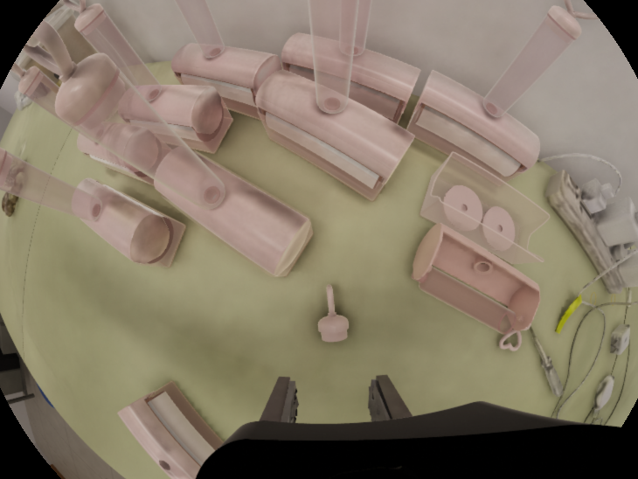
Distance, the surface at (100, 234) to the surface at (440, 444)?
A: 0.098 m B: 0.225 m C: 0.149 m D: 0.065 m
B: 0.225 m
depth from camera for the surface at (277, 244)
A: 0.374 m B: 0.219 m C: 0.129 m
C: 0.129 m
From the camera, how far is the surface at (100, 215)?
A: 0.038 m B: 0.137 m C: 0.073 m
B: 0.137 m
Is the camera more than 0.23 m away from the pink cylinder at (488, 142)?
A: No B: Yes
A: No
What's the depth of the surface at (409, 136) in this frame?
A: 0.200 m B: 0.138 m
B: 0.138 m
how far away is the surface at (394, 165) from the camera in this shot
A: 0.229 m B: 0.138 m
B: 0.138 m
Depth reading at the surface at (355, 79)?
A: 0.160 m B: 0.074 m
A: 0.160 m
